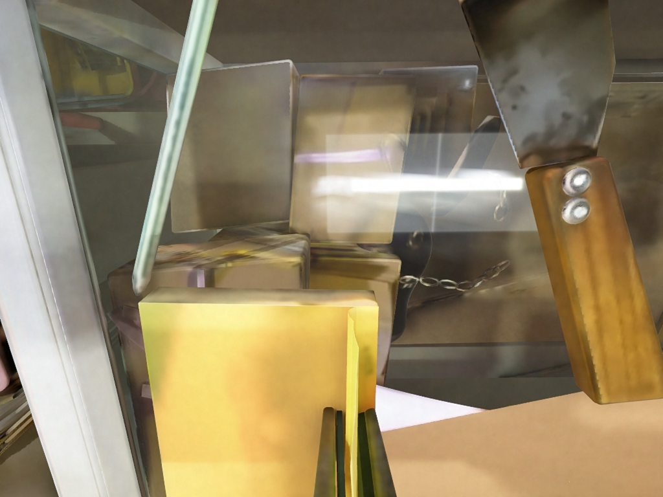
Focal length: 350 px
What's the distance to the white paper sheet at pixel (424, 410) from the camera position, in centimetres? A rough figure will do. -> Maybe 21 centimetres.
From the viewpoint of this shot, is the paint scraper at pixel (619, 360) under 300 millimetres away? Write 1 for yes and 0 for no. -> 1
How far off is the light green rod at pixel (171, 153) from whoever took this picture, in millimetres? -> Maybe 152 millimetres.
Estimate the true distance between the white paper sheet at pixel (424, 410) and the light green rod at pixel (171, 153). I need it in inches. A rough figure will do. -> It's about 8 inches.
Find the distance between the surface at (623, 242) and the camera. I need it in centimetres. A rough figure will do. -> It's roughly 16 centimetres from the lens.
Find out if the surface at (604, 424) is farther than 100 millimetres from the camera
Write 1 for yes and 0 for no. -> 1
